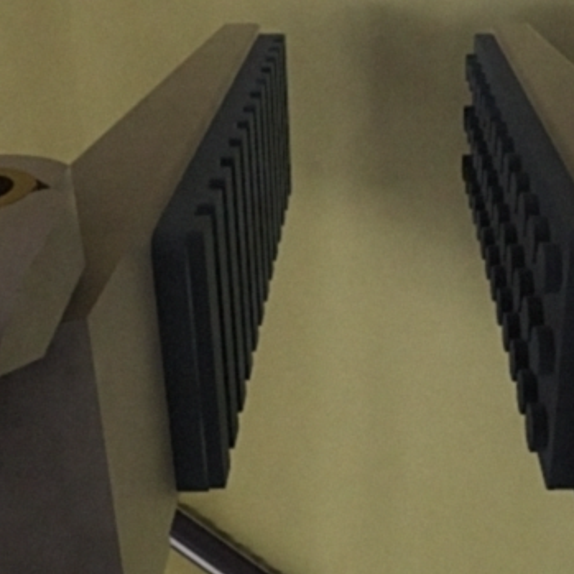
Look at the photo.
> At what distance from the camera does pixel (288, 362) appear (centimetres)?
It's about 17.6 cm away.
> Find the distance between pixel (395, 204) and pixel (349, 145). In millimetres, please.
Around 13 mm, point to point.
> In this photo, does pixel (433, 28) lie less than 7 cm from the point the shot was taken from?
nope
